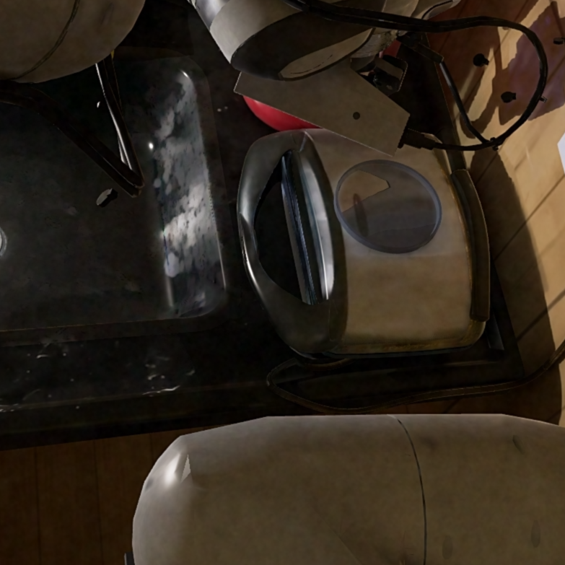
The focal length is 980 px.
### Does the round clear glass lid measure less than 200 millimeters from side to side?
yep

